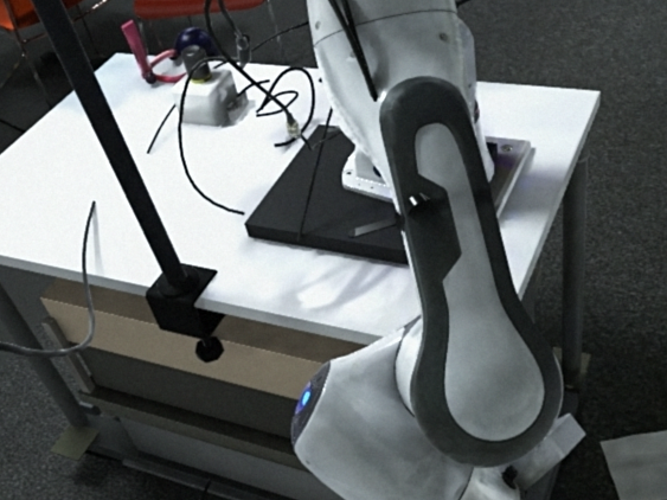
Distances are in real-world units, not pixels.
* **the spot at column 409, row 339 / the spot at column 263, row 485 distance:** 1.17 m
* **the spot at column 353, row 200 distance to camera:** 1.23 m
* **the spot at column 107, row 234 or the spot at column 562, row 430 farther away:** the spot at column 107, row 234
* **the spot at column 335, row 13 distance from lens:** 0.58 m
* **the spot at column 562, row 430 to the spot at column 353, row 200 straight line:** 0.62 m
